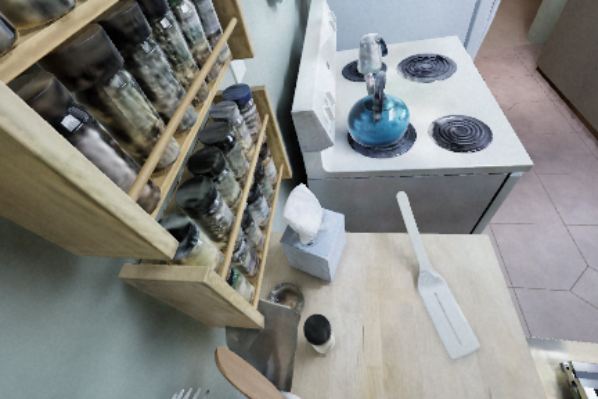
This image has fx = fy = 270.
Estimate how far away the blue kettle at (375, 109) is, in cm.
83.4
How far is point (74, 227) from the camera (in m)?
0.18
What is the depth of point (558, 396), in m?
0.49
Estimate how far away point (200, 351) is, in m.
0.41
